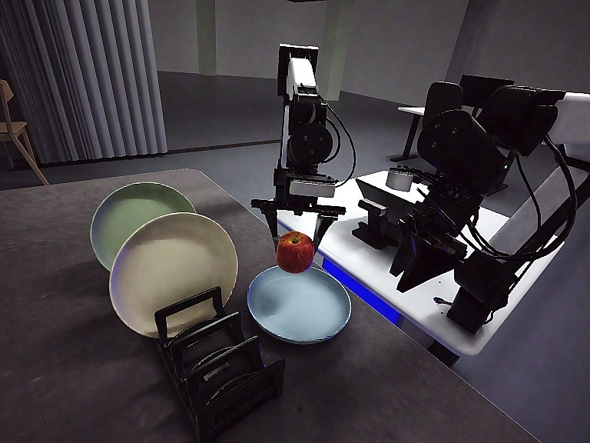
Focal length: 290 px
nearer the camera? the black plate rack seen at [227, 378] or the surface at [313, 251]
the black plate rack seen at [227, 378]
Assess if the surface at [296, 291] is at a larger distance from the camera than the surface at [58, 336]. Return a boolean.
true
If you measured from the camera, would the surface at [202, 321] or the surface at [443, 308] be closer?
the surface at [202, 321]
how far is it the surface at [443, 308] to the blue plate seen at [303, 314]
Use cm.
29.6cm
